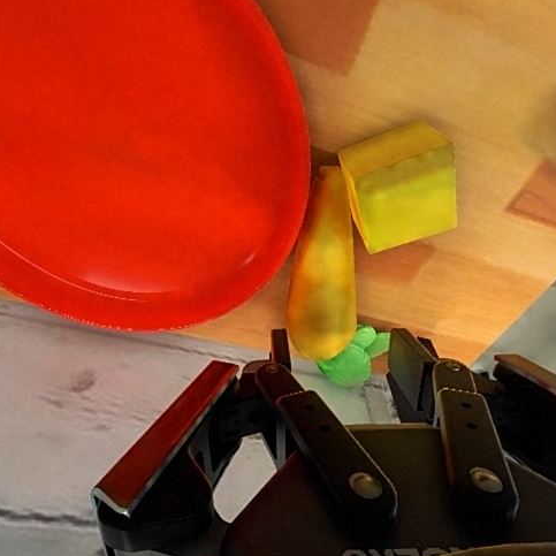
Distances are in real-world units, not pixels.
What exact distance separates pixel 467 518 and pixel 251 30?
164 millimetres

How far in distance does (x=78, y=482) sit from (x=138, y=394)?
0.172 ft

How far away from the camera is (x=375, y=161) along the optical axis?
0.150 metres

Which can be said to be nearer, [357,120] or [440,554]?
[440,554]

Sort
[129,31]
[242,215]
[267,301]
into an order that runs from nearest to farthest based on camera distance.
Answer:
[129,31]
[242,215]
[267,301]

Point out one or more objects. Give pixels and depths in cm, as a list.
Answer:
- yellow toy vegetable [335, 347]: 19.9 cm
- red plate [0, 20]: 14.1 cm
- yellow block [376, 173]: 14.4 cm

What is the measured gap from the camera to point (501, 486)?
6.7 centimetres

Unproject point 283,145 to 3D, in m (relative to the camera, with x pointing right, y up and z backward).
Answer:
(0.002, 0.059, -0.168)

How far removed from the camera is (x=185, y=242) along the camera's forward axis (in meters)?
0.197

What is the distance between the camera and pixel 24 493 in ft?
0.464

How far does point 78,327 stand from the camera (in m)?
0.218

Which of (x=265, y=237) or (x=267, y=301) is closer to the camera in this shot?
(x=265, y=237)

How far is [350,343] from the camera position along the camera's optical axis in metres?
0.229

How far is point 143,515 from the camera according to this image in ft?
0.216

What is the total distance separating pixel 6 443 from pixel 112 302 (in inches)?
3.50

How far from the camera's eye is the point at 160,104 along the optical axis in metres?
0.159

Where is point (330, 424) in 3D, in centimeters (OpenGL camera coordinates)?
(1.3, -3.7, -8.6)

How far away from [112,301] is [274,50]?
160 millimetres
